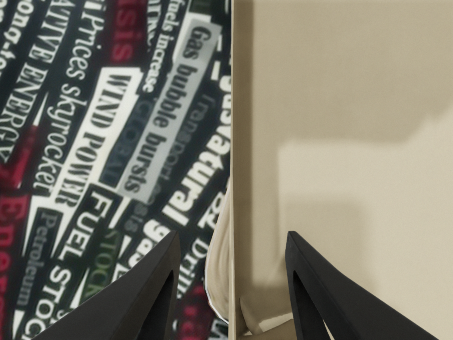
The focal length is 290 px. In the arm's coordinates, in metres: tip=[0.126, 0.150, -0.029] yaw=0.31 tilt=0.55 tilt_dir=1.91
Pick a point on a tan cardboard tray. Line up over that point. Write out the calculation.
Tan cardboard tray: pixel (248, 318)
Going straight down, the gripper lands at: (233, 222)
Offset right in the image ≈ 0.009 m
Offset up in the image ≈ -0.054 m
Image right, in the arm's axes = (cos(yaw), sin(yaw)) = (cos(0.31), sin(0.31)) = (0.952, 0.305)
Image up, in the arm's axes = (-sin(yaw), cos(yaw)) = (-0.305, 0.952)
Move = offset right × image right + offset up × image up = 0.009 × (0.952, 0.305) + (-0.054) × (-0.305, 0.952) = (0.025, -0.049) m
Goal = tip + move = (0.126, 0.150) + (0.025, -0.049) = (0.151, 0.101) m
Distance to move = √(0.025² + (-0.049)²) = 0.055 m
Already lined up (within 0.02 m)? 0.055 ≥ 0.02, so no
